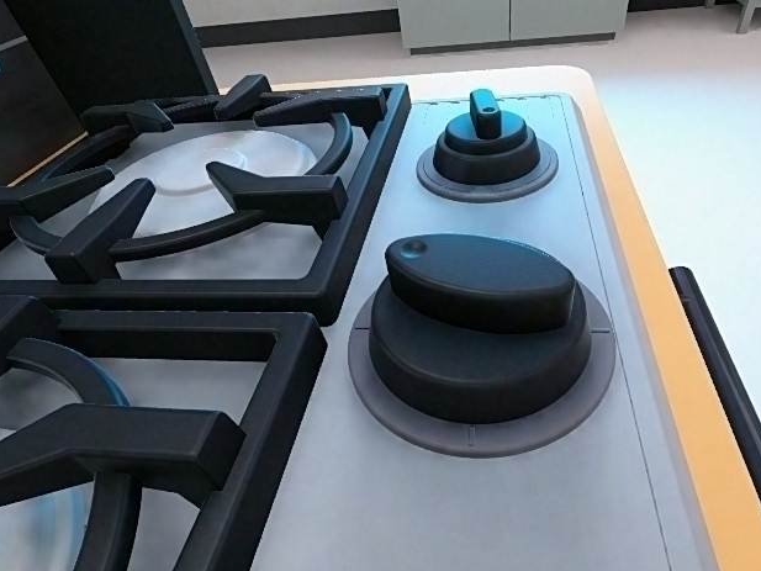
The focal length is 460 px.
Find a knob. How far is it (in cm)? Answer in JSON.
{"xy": [490, 146], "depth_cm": 14.3}
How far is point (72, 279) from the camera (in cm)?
11.7
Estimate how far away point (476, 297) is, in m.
0.084
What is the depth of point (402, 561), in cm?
7.3
